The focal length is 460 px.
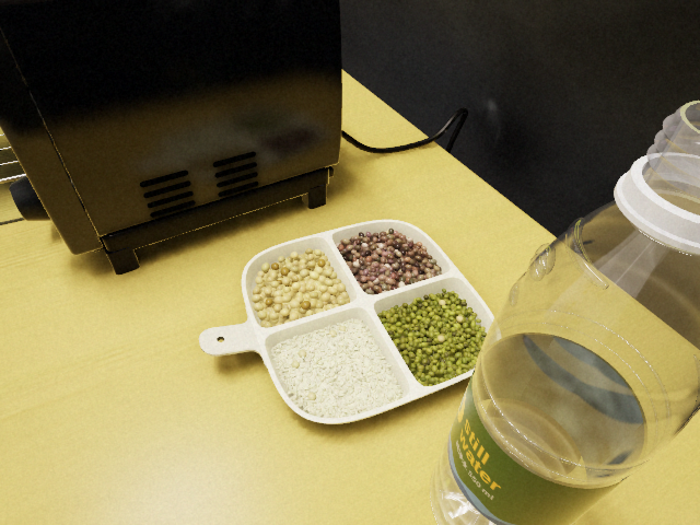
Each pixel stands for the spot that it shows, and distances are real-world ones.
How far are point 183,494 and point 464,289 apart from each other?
0.230 m

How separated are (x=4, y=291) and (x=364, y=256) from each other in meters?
0.281

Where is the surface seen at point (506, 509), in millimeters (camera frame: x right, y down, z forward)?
(61, 96, 180)

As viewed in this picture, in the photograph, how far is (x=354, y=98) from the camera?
0.607m

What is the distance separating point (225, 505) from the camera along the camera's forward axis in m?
0.252

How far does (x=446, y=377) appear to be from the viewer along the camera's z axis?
0.301 metres

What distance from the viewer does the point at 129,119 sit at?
301mm

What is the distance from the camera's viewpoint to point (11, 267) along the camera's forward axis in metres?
0.375

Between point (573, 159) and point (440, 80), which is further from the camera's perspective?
point (440, 80)

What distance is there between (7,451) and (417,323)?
265 millimetres

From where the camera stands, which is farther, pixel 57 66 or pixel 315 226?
pixel 315 226

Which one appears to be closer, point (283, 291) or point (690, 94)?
point (283, 291)

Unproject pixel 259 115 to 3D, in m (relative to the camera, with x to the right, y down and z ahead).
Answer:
(-0.068, -0.110, 0.347)

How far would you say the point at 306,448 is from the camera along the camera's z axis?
0.276 meters

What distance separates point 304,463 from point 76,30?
280mm

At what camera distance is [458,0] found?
1.879 feet

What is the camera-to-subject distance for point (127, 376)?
0.307 meters
